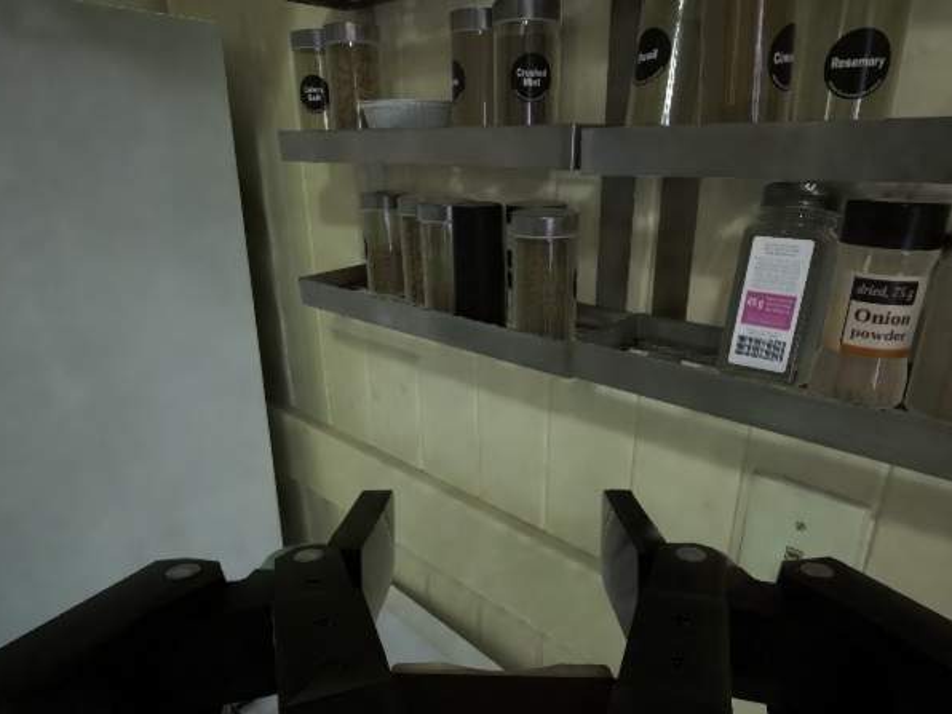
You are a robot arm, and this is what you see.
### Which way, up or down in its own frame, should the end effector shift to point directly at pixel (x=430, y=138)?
up

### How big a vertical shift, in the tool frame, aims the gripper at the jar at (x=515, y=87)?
up: 18.8 cm

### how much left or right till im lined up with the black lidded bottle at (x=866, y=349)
right: 18.7 cm

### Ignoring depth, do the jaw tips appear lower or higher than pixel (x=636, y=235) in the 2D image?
lower

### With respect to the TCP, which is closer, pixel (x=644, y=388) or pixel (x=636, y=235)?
pixel (x=644, y=388)

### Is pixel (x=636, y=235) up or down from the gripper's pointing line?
up

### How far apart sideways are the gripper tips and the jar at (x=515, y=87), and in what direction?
right: 1.4 cm

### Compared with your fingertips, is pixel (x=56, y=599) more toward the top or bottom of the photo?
bottom

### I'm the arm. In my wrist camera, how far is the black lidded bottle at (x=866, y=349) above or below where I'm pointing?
up: 2.8 cm

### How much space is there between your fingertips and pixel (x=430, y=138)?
33.7 cm

